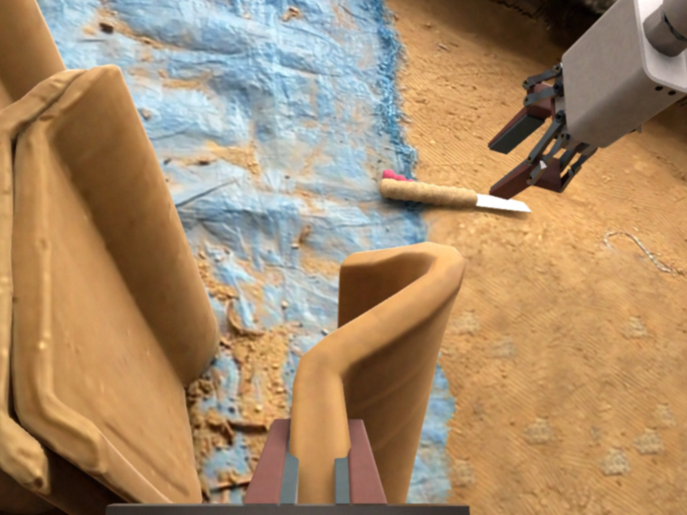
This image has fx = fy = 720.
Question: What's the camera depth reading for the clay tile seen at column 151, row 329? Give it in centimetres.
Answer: 49.1 centimetres

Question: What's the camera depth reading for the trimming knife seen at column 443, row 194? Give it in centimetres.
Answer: 72.4 centimetres

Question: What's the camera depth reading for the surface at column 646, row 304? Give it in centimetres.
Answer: 72.0 centimetres

